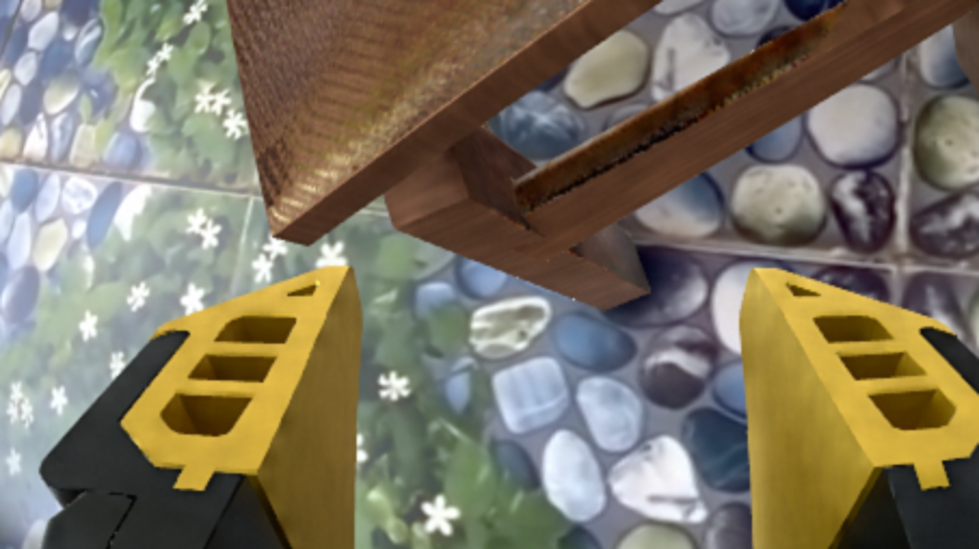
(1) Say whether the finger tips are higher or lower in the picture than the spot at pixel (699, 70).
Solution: The finger tips are lower in the picture.
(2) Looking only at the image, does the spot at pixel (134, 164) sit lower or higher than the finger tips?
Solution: In the image, the spot at pixel (134, 164) appears higher than the finger tips.
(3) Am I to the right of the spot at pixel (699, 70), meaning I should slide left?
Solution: no
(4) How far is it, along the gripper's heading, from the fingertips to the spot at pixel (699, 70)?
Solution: 29.2 centimeters along the approach axis.
